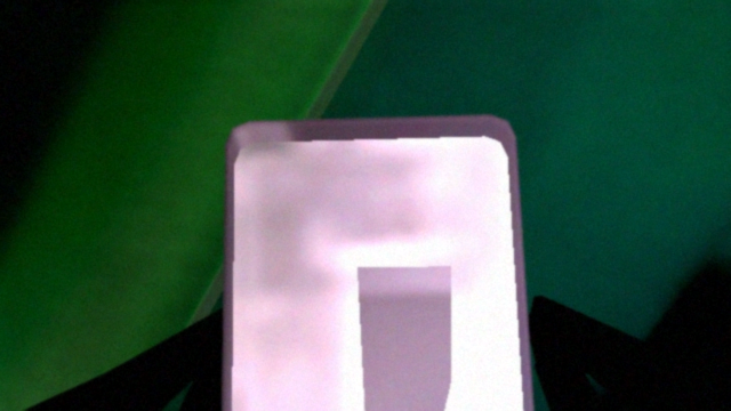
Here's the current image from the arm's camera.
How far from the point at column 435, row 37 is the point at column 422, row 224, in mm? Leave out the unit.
169
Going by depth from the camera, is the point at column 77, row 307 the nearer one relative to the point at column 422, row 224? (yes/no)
No.
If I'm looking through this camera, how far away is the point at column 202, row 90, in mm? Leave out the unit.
213
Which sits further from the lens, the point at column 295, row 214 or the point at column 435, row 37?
point at column 435, row 37
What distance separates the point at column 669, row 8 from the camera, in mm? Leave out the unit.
200
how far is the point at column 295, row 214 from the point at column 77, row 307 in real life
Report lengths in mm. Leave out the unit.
257
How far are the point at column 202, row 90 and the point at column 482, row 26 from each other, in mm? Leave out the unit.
195
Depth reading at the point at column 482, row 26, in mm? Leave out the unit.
203
